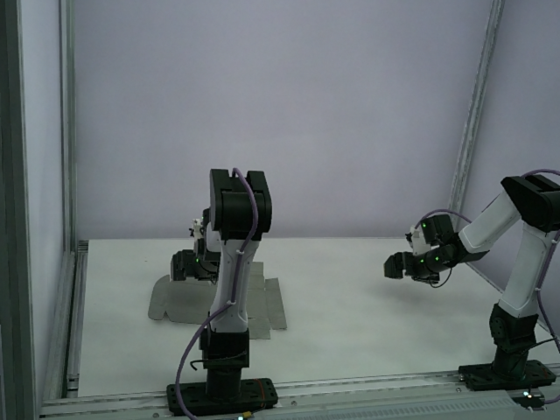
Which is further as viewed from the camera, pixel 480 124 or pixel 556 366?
pixel 480 124

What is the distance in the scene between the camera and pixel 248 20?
5.532 feet

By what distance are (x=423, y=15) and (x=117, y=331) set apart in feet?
4.051

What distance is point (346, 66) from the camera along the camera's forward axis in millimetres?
1805

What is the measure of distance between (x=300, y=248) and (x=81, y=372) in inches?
32.43

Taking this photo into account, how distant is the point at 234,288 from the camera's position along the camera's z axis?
40.10 inches

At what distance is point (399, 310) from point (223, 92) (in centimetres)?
76.8

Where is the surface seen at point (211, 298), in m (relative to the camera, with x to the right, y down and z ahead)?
(-0.166, 0.215, 1.491)

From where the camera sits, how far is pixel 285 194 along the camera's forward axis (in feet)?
6.250

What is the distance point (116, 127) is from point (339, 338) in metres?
0.839

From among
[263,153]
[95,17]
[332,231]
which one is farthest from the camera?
[332,231]

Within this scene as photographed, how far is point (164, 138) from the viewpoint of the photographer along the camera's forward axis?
174.5cm

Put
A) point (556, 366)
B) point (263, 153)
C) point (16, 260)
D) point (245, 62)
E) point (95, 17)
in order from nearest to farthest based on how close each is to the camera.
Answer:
point (16, 260) < point (556, 366) < point (95, 17) < point (245, 62) < point (263, 153)

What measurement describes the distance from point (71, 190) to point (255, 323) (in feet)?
2.210

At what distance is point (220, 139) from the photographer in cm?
178.7

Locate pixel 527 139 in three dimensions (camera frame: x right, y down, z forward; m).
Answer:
(0.694, -0.198, 1.730)

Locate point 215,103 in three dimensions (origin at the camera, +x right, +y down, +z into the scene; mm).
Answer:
(-182, -302, 1746)

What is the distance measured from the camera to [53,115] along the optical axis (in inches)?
56.13

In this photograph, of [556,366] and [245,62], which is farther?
[245,62]

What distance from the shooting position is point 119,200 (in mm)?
1777

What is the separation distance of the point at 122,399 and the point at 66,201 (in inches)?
29.30

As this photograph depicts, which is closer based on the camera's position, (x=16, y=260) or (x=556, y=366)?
(x=16, y=260)

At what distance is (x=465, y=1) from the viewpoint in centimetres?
182.7
